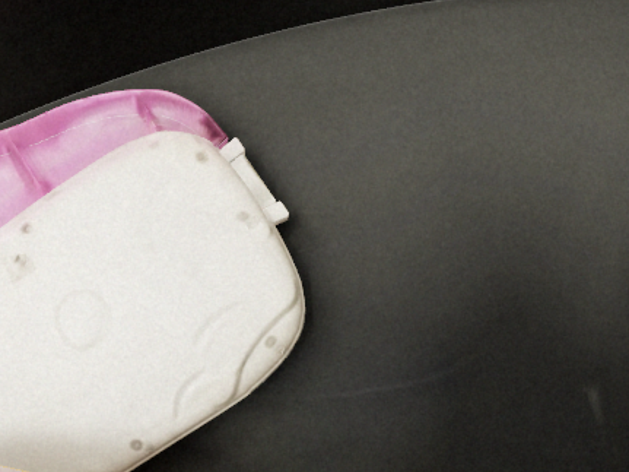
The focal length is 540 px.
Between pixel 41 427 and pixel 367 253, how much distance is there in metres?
0.154

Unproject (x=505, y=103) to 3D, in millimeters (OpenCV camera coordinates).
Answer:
(96, -68, 256)

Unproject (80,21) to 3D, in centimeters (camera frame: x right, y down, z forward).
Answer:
(-10.1, -9.8, 21.2)

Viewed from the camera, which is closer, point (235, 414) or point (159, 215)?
point (159, 215)

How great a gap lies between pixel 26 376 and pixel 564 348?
23.8cm

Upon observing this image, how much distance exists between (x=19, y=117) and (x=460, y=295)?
0.755 ft

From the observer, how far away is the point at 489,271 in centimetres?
24.0

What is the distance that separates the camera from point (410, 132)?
0.815ft

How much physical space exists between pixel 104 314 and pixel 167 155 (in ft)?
0.215

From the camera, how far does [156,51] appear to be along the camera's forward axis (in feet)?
0.868

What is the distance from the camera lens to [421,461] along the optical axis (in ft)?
0.730

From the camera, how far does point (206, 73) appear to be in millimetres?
245

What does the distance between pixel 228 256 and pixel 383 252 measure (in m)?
0.073

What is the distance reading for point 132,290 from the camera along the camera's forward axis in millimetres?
192

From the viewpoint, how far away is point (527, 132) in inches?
10.03

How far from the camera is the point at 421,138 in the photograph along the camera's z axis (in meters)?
0.248

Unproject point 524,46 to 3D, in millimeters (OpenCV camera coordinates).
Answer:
(113, -104, 264)

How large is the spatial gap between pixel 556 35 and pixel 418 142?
0.113m

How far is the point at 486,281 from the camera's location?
0.239m
